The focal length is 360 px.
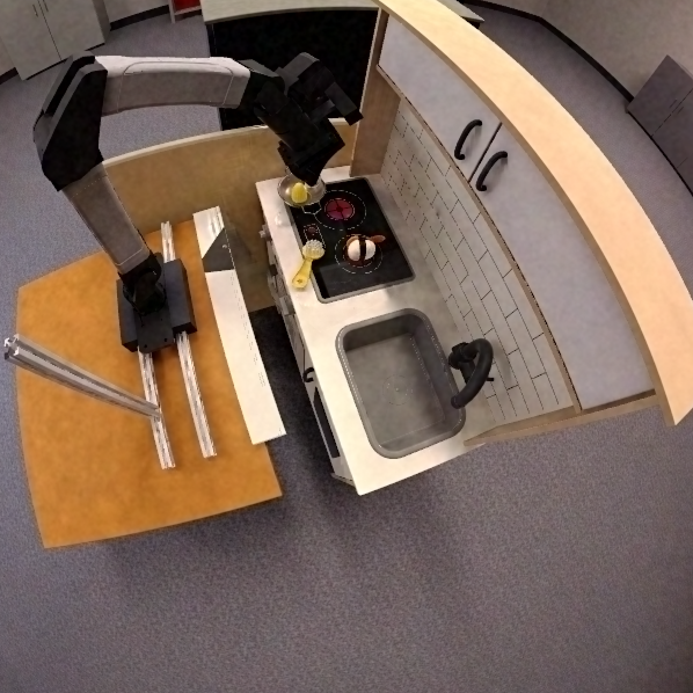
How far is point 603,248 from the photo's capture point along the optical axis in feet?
0.681

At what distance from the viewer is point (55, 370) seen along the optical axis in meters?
0.281

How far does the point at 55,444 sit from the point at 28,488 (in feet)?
2.858

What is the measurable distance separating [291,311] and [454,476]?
34.43 inches

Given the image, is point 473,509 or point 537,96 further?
point 473,509

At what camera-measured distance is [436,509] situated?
1.138 m

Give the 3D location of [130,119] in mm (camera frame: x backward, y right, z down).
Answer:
(-1592, -1276, -1346)

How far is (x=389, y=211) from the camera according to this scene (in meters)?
0.715

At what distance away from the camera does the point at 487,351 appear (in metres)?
0.473

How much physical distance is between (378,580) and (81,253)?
1783mm

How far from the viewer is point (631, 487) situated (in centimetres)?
122.9

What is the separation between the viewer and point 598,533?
3.771ft

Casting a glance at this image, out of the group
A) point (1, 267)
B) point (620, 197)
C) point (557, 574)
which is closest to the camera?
point (620, 197)

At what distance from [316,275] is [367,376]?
8.07 inches

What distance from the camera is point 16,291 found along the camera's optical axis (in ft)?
3.925

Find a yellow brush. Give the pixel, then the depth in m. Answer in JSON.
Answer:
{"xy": [309, 253], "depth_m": 0.637}

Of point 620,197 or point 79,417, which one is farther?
point 79,417

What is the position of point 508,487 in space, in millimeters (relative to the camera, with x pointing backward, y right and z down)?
(-1186, 600, 520)
